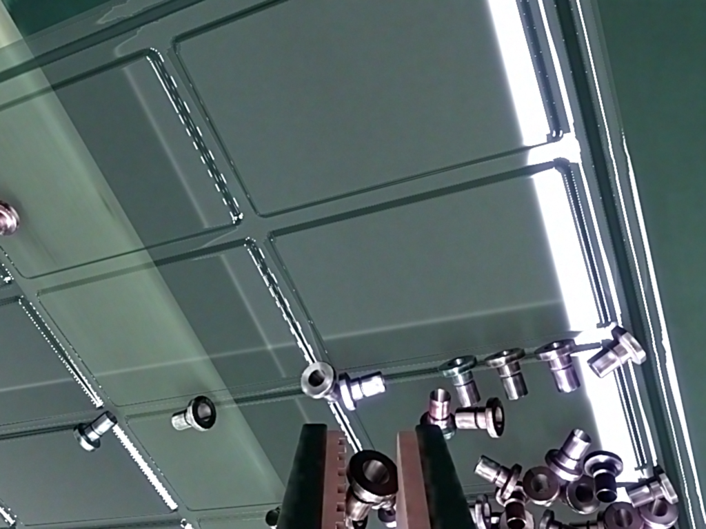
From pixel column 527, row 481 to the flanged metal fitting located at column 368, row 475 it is 2.9 inches.
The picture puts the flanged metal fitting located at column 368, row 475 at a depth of 4.8 inches.
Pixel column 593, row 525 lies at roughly 7.2 inches from the camera.
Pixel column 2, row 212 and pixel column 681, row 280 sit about 6.1 inches from each other.
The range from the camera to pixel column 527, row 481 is 7.1 inches.
